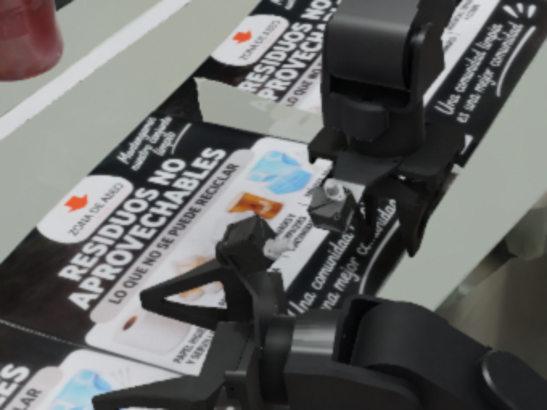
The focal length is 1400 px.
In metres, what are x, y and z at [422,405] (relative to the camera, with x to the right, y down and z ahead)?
(0.087, 0.118, 0.831)

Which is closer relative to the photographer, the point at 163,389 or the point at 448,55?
the point at 163,389

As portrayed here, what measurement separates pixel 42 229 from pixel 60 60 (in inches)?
11.06

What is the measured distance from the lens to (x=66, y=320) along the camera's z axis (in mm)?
1076

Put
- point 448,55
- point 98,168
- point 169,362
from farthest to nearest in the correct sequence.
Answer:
point 448,55 > point 98,168 > point 169,362

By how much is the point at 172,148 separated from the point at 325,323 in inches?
17.42

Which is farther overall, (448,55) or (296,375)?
(448,55)

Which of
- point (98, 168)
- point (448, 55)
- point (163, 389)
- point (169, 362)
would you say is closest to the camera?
point (163, 389)

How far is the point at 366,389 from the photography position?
82.7 cm

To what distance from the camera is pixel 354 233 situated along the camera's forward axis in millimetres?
1132

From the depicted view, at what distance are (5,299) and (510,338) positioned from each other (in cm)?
55.9

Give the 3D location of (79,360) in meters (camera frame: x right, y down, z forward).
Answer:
(-0.144, 0.116, 1.037)

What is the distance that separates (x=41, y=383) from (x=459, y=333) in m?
0.33

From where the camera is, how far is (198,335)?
1.05m

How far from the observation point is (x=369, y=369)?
82.9 cm

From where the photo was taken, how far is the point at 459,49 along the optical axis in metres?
1.35

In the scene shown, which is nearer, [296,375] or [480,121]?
[296,375]

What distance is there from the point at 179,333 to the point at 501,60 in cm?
45.9

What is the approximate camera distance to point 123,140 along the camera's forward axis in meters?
1.27

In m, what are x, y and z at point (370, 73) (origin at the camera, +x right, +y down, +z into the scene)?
(0.067, -0.091, 0.971)

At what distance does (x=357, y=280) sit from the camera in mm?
1084

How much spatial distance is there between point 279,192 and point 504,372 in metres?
0.38

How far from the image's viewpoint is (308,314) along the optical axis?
2.817 ft
